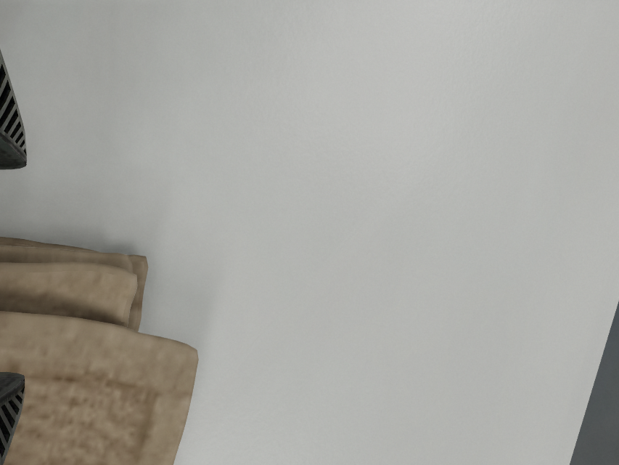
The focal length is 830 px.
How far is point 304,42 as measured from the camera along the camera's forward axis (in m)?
0.343

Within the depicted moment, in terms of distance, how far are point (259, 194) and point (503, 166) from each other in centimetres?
14.4

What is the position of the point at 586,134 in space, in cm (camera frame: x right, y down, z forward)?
(15.2, -5.3, 45.4)

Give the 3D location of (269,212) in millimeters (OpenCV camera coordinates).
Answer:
(-16, -8, 345)

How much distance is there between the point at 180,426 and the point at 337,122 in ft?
0.483

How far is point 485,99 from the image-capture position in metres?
0.407

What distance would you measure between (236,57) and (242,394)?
0.138 m

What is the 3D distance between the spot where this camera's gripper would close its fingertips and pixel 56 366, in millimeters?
61

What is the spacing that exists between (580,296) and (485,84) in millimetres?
144

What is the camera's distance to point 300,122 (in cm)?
34.7

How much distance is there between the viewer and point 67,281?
0.849 ft

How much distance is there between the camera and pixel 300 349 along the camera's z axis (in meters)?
0.364

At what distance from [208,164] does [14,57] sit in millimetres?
81

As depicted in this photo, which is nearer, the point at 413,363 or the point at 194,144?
the point at 194,144

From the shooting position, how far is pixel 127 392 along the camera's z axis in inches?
10.67

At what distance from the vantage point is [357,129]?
0.365m

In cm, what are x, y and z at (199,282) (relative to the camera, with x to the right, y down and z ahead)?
(-4.3, 2.0, 33.1)

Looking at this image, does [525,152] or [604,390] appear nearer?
[525,152]

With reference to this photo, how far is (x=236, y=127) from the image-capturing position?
331 mm

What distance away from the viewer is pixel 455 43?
39.0cm

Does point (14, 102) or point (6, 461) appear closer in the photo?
point (14, 102)

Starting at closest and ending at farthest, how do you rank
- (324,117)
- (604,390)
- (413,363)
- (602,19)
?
(324,117)
(413,363)
(602,19)
(604,390)

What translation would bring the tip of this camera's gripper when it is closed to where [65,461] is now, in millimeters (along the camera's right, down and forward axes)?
(-5, 63, 61)

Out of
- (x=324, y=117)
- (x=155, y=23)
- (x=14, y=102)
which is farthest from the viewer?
(x=324, y=117)

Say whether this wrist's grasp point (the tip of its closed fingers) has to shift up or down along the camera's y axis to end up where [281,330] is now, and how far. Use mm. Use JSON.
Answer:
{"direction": "down", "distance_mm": 33}

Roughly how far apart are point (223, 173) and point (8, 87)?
153mm

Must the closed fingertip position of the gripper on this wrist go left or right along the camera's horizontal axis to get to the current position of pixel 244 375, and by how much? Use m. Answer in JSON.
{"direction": "right", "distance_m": 0.044}
